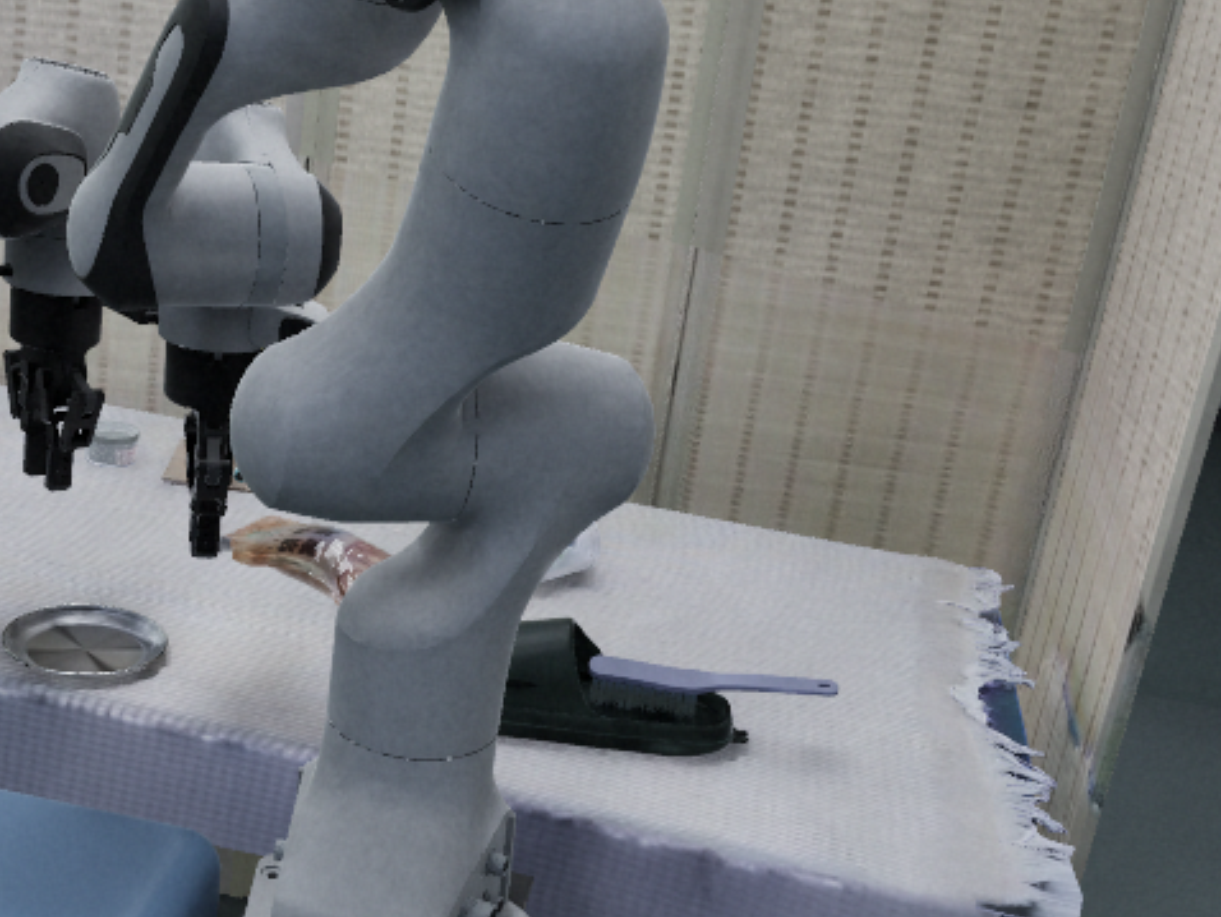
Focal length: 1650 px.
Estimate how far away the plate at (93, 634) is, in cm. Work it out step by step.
True size ≈ 13.6 cm
Edges: (3, 641), (167, 641)
Size in the image = 167 - 3 = 164 px
Depth = focal length * true size / size in the image = 1650 * 13.6 / 164 = 136.8 cm
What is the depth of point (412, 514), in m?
0.95
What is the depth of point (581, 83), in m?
0.76
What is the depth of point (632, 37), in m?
0.76
